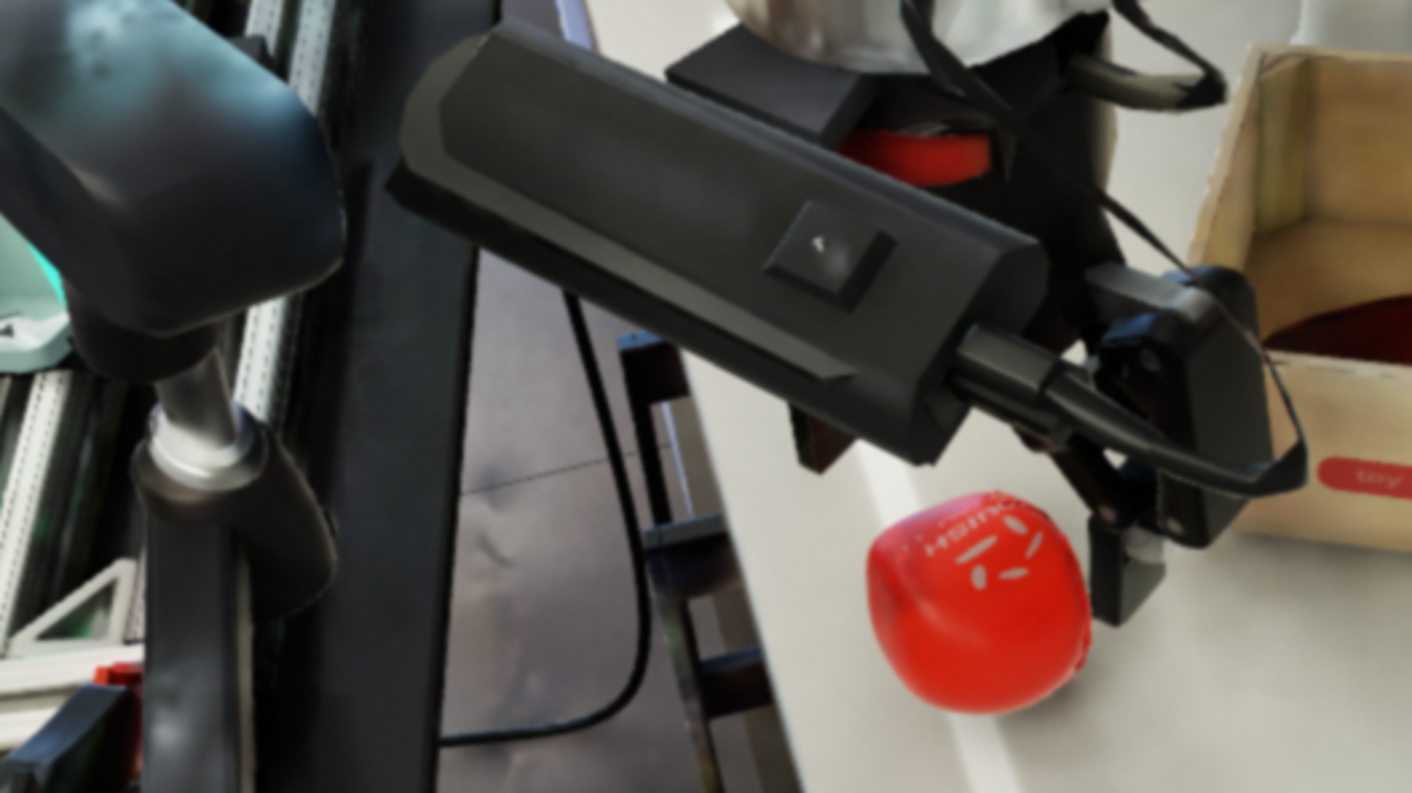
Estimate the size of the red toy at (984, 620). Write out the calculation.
Physical span ≈ 5.6 cm
Edges: (944, 501), (1014, 709)
Span in the image = √((1014 - 944)² + (709 - 501)²) = 219 px
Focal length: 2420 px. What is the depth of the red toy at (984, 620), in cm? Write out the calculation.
Depth = focal length · physical span / span in the image = 2420 · 5.6 / 219 = 61.9 cm
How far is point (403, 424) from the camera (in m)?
0.879
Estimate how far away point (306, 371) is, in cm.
88.0
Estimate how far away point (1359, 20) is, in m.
0.750
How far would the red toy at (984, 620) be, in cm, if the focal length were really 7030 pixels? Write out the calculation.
Depth = focal length · physical span / span in the image = 7030 · 5.6 / 219 = 179.8 cm
